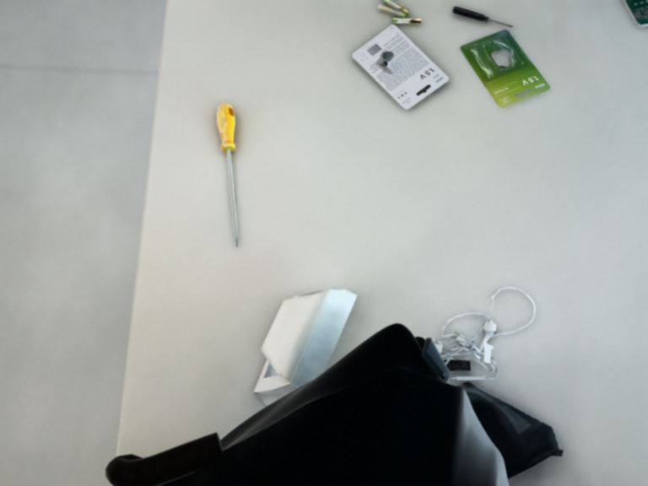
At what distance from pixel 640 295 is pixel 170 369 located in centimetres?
60.7

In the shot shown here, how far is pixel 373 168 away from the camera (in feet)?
6.506

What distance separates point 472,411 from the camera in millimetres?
1553

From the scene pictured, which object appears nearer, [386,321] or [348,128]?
[386,321]

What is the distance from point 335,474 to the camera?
1475 mm

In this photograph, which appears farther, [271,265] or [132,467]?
[271,265]

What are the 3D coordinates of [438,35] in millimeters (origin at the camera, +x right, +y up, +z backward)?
(163, 295, -2108)

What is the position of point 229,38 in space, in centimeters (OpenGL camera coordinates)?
(-13.3, 28.9, -209.1)

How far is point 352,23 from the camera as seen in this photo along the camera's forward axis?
211.4 cm

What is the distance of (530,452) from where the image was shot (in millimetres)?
1737

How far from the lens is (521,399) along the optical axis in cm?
181.1

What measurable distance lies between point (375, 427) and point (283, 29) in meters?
0.785

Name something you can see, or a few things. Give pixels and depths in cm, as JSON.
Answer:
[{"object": "green battery blister pack", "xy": [531, 75], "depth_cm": 207.4}, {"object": "white battery blister pack", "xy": [400, 59], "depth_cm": 206.9}, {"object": "white earphones", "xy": [488, 325], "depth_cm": 184.5}, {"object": "yellow handled screwdriver", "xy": [224, 112], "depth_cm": 199.2}, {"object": "white box", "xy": [309, 346], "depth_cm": 177.0}]

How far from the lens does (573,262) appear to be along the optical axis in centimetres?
191.7

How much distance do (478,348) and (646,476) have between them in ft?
0.835

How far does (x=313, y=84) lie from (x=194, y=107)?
0.169m

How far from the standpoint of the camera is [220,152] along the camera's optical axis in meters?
1.988

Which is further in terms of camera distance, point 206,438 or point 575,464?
point 575,464
